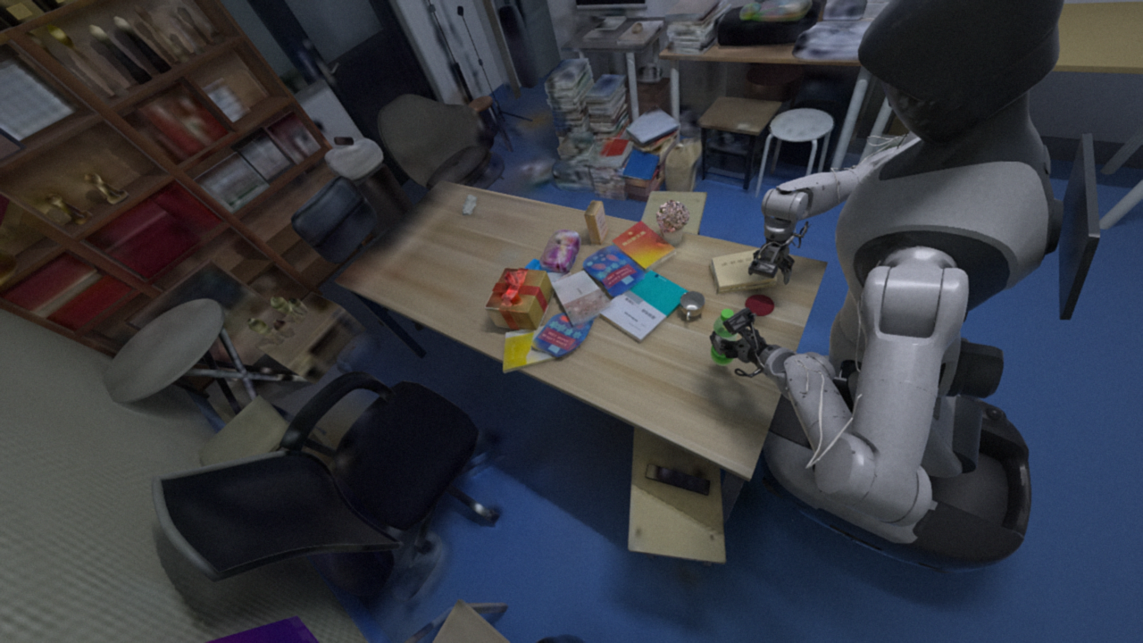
Query: Can you tell me which is farther away, the gift box at pixel (515,304) or the purple pink package at pixel (556,252)?
Result: The purple pink package
Query: Can you tell me which is farther away, the wooden stool at pixel (655,515) or the orange yellow book at pixel (638,238)?
Result: The orange yellow book
Query: how wide the gift box at pixel (515,304) is? Report lengths in metres.
Result: 0.21 metres
